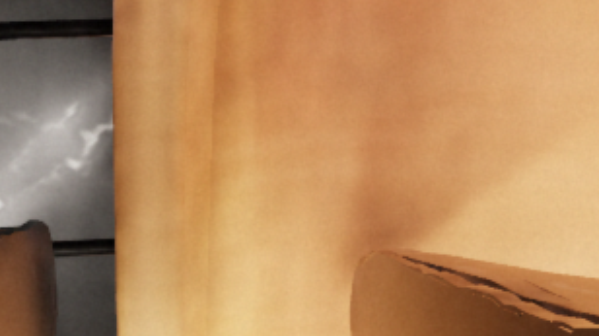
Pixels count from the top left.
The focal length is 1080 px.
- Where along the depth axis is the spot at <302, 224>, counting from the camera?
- 11.8 centimetres from the camera.
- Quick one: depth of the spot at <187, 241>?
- The camera is 10.8 centimetres from the spot at <187, 241>.
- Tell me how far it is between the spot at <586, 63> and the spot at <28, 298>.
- That's roughly 6.1 centimetres.
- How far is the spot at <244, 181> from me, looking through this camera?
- 11.2 centimetres.
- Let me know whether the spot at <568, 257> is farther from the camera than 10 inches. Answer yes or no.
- No
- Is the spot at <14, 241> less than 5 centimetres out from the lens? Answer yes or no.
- No
